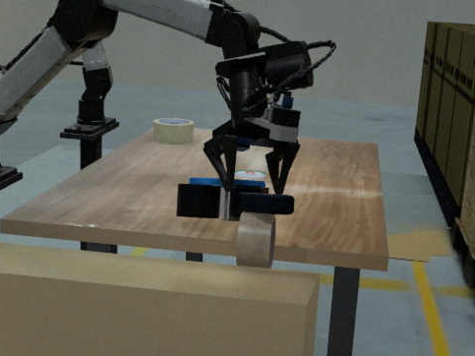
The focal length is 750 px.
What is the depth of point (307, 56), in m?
1.138
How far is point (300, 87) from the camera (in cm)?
113.4
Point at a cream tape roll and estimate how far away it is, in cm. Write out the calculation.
Position in the image: (166, 129)
Endpoints: (153, 131), (193, 131)
Size in the image = 193 - 153 = 40 px
Physical size ≈ 9.7 cm
Distance from the camera = focal length * physical size / size in the image = 750 * 9.7 / 40 = 181.9 cm
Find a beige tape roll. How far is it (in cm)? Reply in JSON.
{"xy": [253, 238], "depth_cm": 107.8}
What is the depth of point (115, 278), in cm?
102.4
